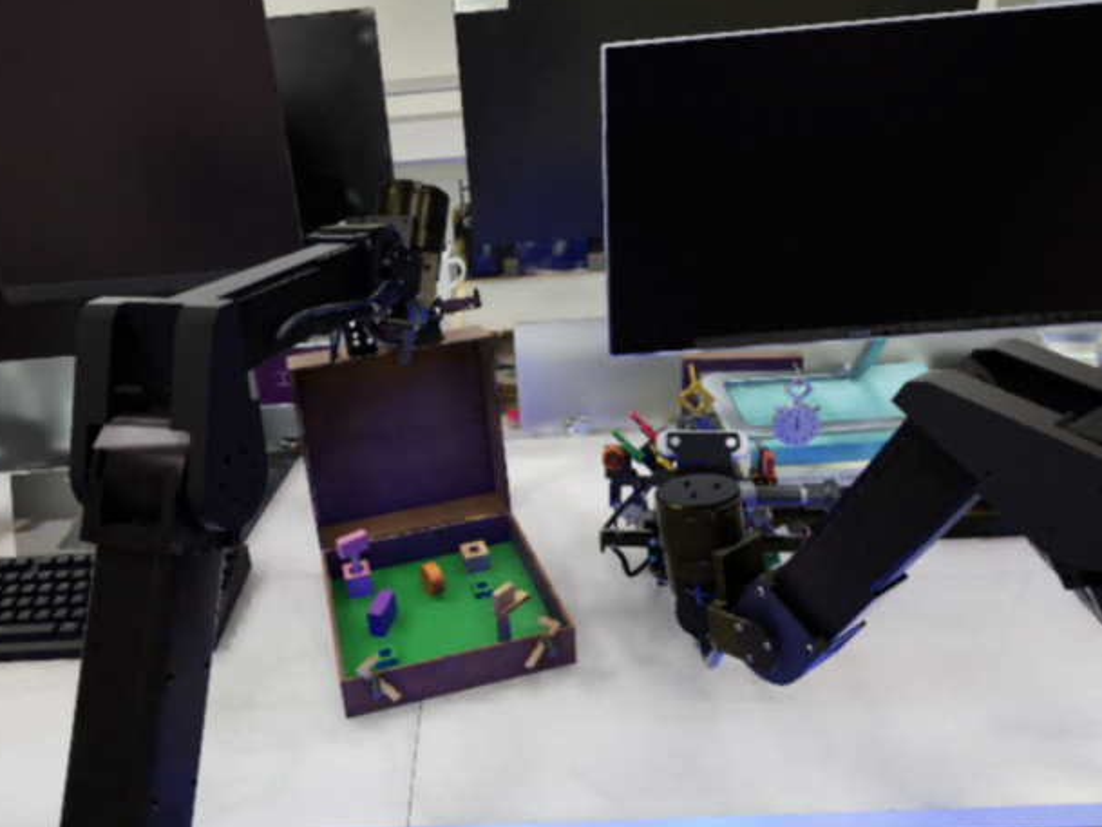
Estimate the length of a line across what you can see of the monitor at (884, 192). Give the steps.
True size: about 33.0 cm
Opposite edges: (869, 20), (898, 338)
Size in pixels = sqrt((898 - 869)^2 + (338 - 20)^2) = 319 px
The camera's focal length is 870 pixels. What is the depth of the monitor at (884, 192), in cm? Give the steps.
Distance from the camera = focal length * true size / size in pixels = 870 * 33.0 / 319 = 90.0 cm
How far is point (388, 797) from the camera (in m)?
0.670
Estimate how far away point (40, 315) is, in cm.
138.8
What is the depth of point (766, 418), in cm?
97.6
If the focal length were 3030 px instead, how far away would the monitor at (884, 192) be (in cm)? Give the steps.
Distance from the camera = focal length * true size / size in pixels = 3030 * 33.0 / 319 = 313.4 cm
